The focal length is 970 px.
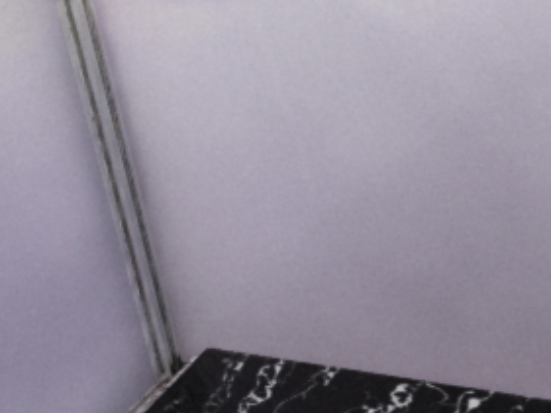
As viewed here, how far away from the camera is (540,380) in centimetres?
102.5

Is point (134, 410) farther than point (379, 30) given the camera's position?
Yes

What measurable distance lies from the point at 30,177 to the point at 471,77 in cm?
46.2

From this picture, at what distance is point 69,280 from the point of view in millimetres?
1093

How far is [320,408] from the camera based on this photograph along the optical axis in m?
1.055

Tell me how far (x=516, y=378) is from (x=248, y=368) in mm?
305

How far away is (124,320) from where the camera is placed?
1185 millimetres

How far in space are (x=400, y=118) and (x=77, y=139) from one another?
1.203ft

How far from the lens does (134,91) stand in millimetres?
1099

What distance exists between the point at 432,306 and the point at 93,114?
1.402 ft

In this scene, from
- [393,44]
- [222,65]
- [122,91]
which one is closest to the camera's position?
[393,44]

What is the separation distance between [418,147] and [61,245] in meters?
0.406

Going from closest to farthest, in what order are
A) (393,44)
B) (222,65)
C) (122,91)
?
(393,44) < (222,65) < (122,91)

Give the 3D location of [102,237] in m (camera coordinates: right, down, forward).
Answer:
(-0.205, 0.037, 1.141)

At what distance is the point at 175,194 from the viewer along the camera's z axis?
3.735 feet

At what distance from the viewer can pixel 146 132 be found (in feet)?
3.666

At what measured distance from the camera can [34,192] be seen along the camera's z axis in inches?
40.77

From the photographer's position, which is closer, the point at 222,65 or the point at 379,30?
the point at 379,30

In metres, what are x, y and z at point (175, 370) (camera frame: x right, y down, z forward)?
(-0.128, 0.211, 1.232)

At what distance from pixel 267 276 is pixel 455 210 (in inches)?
9.79

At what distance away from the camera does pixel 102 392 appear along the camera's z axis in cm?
115.6

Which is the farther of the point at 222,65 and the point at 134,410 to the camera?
the point at 134,410

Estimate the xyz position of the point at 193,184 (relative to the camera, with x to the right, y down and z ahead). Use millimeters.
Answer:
(-95, -25, 1120)
